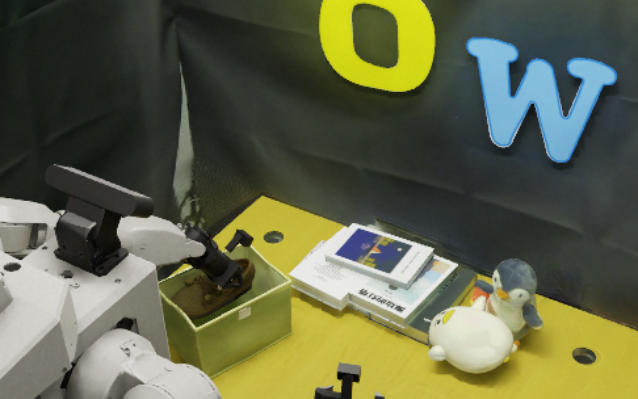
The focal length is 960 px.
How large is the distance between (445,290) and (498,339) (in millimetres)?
264

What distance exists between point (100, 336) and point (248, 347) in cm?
96.3

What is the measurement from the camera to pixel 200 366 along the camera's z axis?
7.246 feet

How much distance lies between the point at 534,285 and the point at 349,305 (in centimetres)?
47.4

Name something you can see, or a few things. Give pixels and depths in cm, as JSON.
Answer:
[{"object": "white book", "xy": [335, 290], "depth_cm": 237.9}, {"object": "white plush duck", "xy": [462, 347], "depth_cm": 218.3}, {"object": "plush penguin", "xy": [507, 286], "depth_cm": 219.7}]

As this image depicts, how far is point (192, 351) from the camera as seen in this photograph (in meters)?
2.201

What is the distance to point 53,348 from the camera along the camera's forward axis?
116.8 centimetres

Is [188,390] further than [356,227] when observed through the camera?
No

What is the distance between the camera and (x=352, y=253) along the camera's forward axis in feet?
8.019

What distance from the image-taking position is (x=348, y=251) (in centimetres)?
245.3

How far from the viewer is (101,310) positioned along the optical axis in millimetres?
1307

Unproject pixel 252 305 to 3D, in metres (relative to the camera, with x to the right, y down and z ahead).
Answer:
(-0.153, 0.245, 2.220)

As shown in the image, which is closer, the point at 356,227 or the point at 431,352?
the point at 431,352

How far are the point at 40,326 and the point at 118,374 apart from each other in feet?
0.565

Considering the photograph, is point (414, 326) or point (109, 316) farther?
point (414, 326)

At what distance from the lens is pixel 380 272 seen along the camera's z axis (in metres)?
2.382

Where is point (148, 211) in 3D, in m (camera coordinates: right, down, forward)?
(-0.238, 0.018, 1.337)

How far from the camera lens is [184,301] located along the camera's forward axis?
7.424ft
